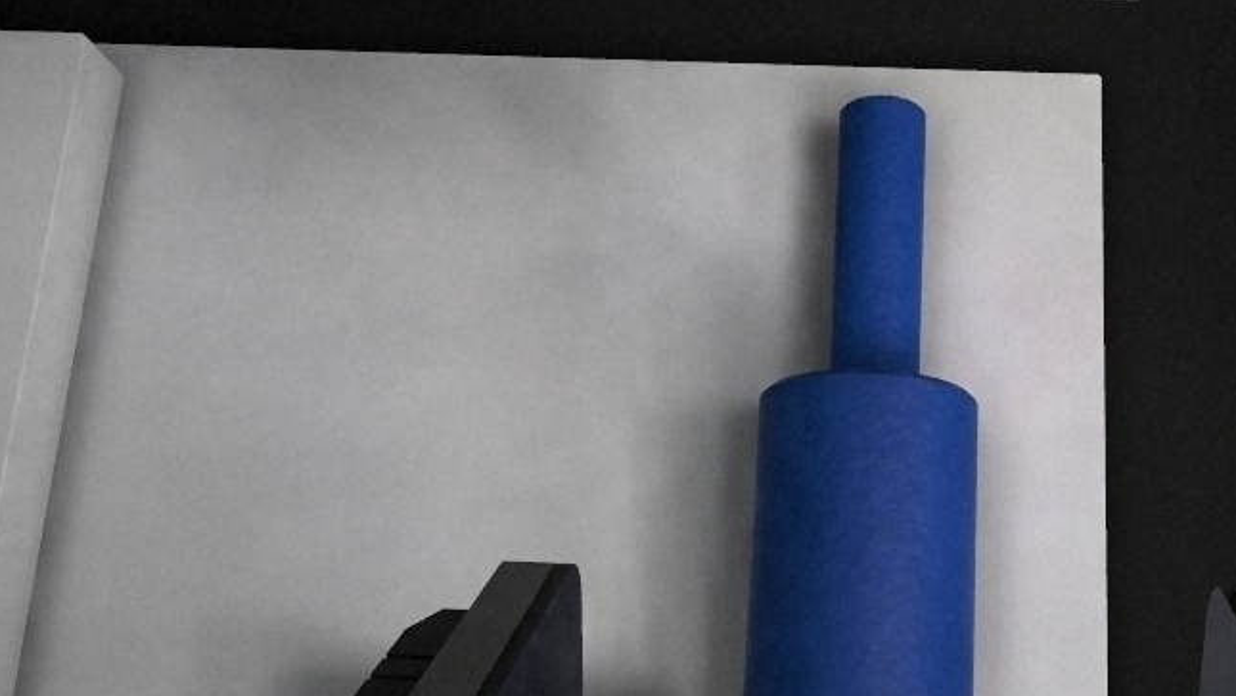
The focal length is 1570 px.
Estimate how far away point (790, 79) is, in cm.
26.9
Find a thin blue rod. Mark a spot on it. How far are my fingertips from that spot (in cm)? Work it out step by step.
Where the fingertips would meet: pixel (891, 676), depth ≈ 15.1 cm
Thin blue rod: pixel (865, 204), depth ≈ 24.8 cm
Ahead = object depth − fingertip depth = 24.8 − 15.1 = 9.7 cm
Right of the fingertips ≈ -0.2 cm
Down from the fingertips ≈ -5.6 cm
Total distance = √(ahead² + right² + down²) = √(9.7² + (-0.2)² + (-5.6)²) = 11.2 cm
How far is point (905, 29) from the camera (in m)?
0.278
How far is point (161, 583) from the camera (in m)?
0.245
